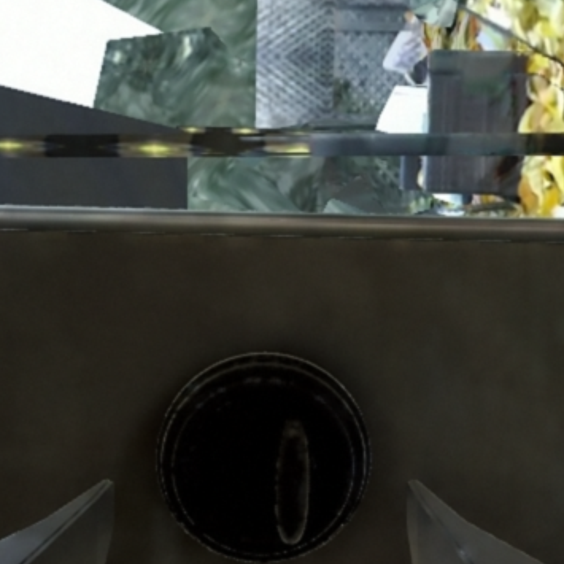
Q: distance between the spot at pixel (420, 245) and the spot at pixel (32, 254)?
Options: 11.2 cm | 6.6 cm
=> 11.2 cm
What's the z-distance of the spot at pixel (550, 286) from the camera?
Options: 121.9 cm | 64.8 cm | 18.3 cm | 34.4 cm
=> 18.3 cm
Find the distance between the spot at pixel (119, 506) and the camera.
Options: 12.1 cm | 7.4 cm | 4.5 cm | 19.9 cm
=> 19.9 cm
How far into the scene is the spot at pixel (467, 450), counting from the camera?
Options: 31.7 cm | 19.3 cm
=> 19.3 cm
What is the true 3D distance from the spot at pixel (199, 475) to the spot at pixel (550, 286)?
Options: 6.3 cm | 3.5 cm | 11.4 cm | 1.9 cm
=> 11.4 cm
For this image, determine the depth of the spot at pixel (199, 475).
Options: 5.1 cm | 9.7 cm | 18.5 cm | 2.7 cm
=> 18.5 cm
the depth at the spot at pixel (480, 413)?
Options: 90.4 cm | 41.5 cm | 196.7 cm | 19.1 cm
=> 19.1 cm
